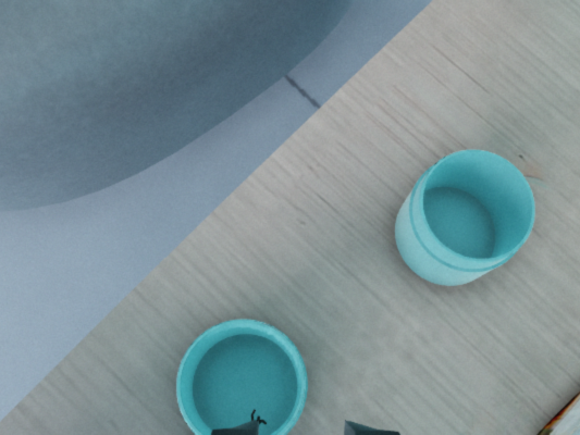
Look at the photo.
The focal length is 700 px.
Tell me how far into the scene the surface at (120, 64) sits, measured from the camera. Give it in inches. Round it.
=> Approximately 17 in.
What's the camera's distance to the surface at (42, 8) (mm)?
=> Approximately 394 mm.
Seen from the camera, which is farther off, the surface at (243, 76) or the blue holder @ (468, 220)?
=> The surface at (243, 76).
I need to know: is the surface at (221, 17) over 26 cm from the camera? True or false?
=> True.
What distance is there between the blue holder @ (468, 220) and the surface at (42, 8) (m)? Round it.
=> Approximately 0.26 m.
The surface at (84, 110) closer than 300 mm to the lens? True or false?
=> False.
